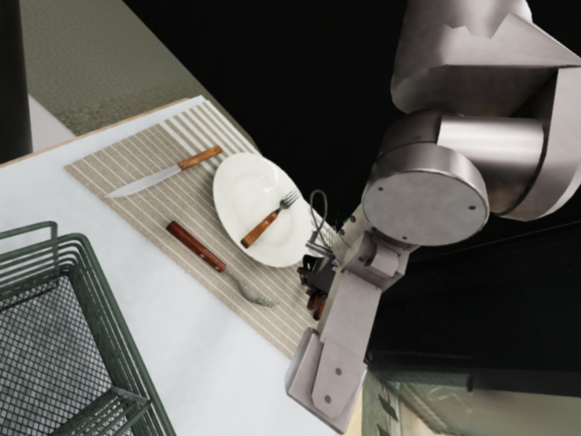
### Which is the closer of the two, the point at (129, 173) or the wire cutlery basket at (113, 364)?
The wire cutlery basket at (113, 364) is nearer the lens.

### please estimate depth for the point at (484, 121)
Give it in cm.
It's about 14 cm away.

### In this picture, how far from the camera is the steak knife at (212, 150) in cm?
Approximately 36 cm.

